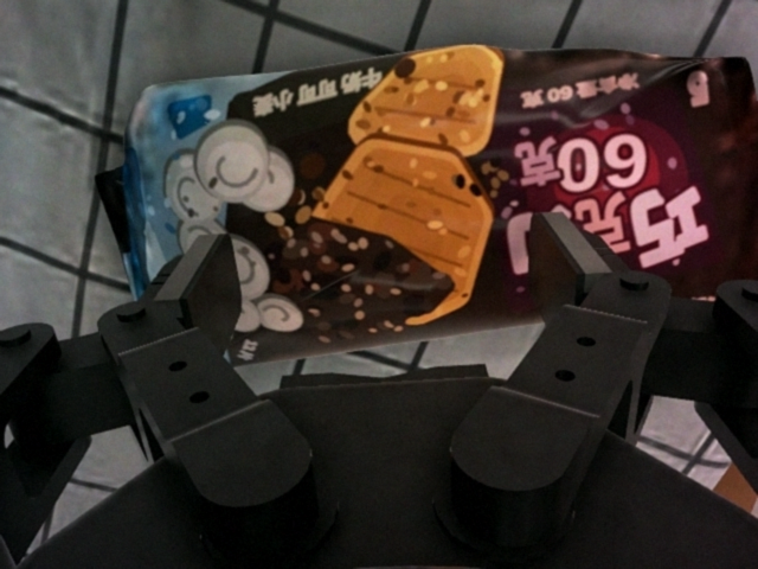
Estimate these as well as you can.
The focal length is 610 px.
Which way, and how far, should the hand shift sideways to be centered on the point at x=192, y=196 (inches)? Leave out the unit. Positive means right. -1.9
From the wrist cam's point of view, where is the point at x=219, y=74 relative to the gripper's aim, horizontally and vertically (inches)? Leave out the unit. Use signs: + is right and up. (-1.8, 1.5)
In your own frame, how far and which ways do you need to move to touch the point at x=31, y=308 (inches)? Leave out the unit. Use signs: + is right and up and forward. (-4.6, -1.4, 1.5)
Where is the point at x=192, y=196 vertically relative to where my hand is pointing, in the wrist camera image (inches)? Leave out the unit. Count up as positive. 0.5
Estimate how much forward motion is left before the fingertips draw even with the point at x=219, y=74. Give it in inches. Leave out the unit. 1.5
